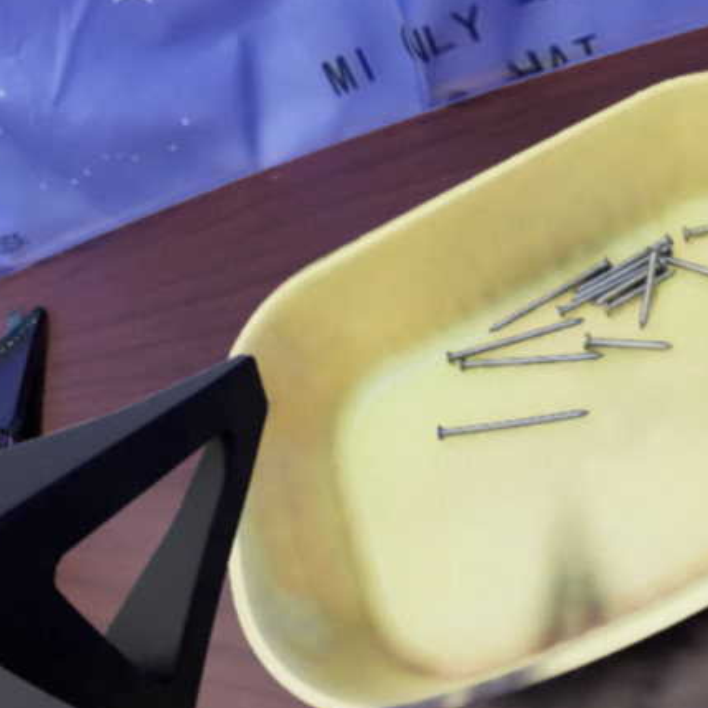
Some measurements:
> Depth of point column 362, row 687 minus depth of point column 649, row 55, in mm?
about -126 millimetres
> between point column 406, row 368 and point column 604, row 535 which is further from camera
point column 406, row 368
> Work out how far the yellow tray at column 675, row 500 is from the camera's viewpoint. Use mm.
about 181 millimetres
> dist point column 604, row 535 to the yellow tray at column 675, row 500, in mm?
about 27 millimetres
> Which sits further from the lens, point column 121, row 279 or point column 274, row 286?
point column 121, row 279
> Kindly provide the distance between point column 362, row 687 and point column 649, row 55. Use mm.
about 352 millimetres
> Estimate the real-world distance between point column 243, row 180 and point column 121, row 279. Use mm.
about 131 millimetres
